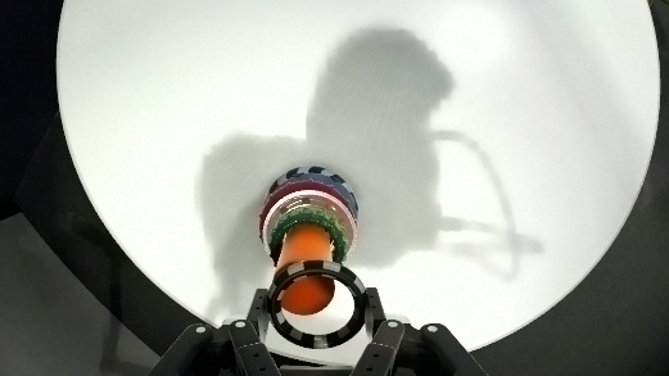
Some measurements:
Q: my fingertips and the green ring at 274,253, less than 44 millimeters apart? (Y/N)
A: N
